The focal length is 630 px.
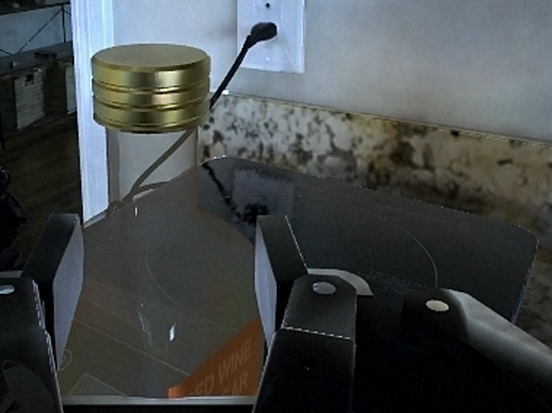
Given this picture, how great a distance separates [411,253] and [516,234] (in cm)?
9.3

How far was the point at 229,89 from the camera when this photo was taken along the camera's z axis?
73.2 cm

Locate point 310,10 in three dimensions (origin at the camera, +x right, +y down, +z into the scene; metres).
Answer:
(0.036, -0.208, 0.657)

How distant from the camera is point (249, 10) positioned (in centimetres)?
67.7

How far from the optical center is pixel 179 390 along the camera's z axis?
16.1 cm

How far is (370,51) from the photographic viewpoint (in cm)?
64.9

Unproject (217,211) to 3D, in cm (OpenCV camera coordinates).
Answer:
(-4.9, 0.4, 51.5)

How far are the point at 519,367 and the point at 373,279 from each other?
1.113 feet

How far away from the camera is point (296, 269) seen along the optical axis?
13.2 cm

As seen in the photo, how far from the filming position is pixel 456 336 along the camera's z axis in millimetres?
108

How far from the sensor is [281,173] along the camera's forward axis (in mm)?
596

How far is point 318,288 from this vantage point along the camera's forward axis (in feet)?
0.39

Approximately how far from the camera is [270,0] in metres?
0.66

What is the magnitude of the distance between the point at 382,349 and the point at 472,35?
55.1 cm

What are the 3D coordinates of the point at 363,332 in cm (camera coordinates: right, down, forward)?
(1.5, 2.2, 11.7)
